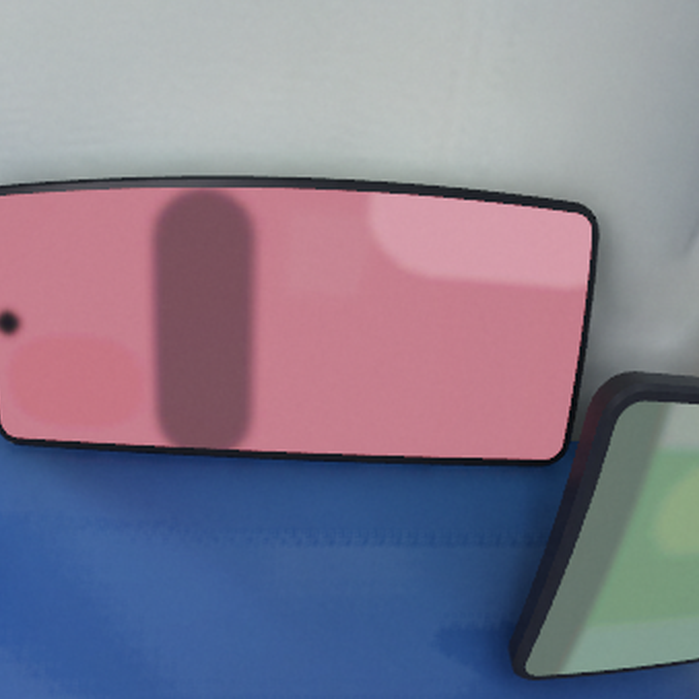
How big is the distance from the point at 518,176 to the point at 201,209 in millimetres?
83

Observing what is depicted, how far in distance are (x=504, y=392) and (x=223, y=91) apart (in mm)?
105

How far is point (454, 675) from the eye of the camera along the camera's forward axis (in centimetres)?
12.5

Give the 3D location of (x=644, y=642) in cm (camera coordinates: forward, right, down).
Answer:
(12.1, 7.3, 6.6)

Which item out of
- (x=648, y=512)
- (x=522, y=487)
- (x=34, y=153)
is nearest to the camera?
(x=648, y=512)

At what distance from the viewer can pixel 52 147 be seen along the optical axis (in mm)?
137

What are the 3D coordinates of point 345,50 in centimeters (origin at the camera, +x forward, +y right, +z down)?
(12.7, 0.1, -6.8)

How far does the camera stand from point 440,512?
156 millimetres

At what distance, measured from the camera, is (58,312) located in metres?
0.146

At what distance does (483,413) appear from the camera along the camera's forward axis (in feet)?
0.533

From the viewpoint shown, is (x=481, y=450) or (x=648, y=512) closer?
(x=648, y=512)

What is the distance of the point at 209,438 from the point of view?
15.7cm

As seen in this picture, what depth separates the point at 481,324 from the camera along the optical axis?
6.17 inches

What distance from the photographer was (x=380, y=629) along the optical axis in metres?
0.132

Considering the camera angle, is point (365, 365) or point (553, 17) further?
point (365, 365)

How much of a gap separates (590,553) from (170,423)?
10.9 centimetres

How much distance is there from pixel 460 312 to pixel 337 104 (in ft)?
0.199
